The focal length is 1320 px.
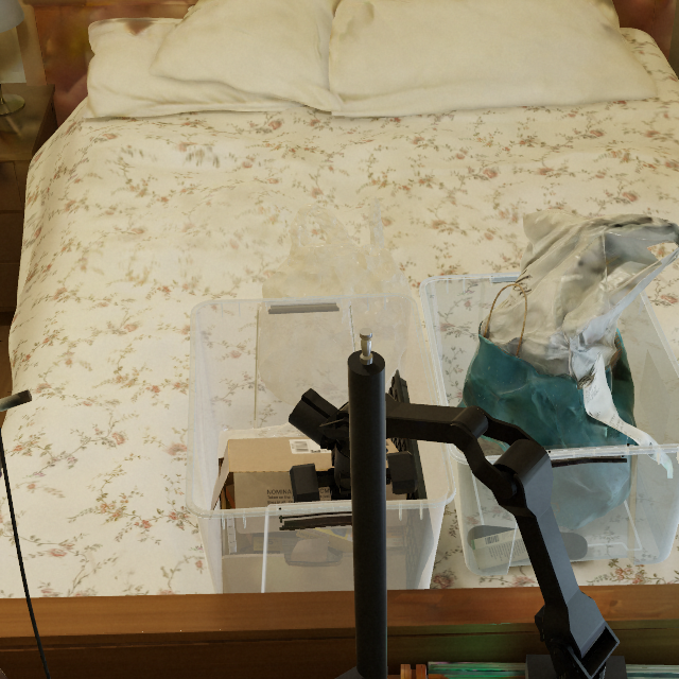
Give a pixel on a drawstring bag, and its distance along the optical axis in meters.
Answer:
(537, 315), 2.112 meters

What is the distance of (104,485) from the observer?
7.453ft

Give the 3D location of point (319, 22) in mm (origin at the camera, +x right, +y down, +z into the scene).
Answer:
(-51, -822, 3431)

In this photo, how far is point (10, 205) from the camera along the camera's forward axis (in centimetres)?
364.2

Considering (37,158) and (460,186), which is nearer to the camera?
(460,186)

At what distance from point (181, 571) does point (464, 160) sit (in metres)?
1.41

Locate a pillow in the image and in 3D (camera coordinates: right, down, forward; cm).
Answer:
(126, 55), at (-54.1, -72.1, 335.8)

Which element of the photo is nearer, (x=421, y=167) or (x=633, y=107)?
(x=421, y=167)

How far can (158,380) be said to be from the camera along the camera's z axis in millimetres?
2504

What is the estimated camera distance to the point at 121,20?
139.35 inches

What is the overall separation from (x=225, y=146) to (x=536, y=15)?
89.8 centimetres

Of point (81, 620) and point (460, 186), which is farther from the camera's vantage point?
point (460, 186)

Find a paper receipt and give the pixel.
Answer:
(595, 395)

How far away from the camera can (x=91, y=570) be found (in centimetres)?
214.2

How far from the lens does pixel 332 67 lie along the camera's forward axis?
10.884 ft

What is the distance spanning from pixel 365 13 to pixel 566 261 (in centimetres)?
139.6

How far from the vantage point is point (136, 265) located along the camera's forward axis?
2.79 m

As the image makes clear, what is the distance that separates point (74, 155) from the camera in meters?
3.21

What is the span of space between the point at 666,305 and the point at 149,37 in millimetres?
1545

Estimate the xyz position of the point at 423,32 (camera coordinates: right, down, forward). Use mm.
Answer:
(211, -769, 3307)
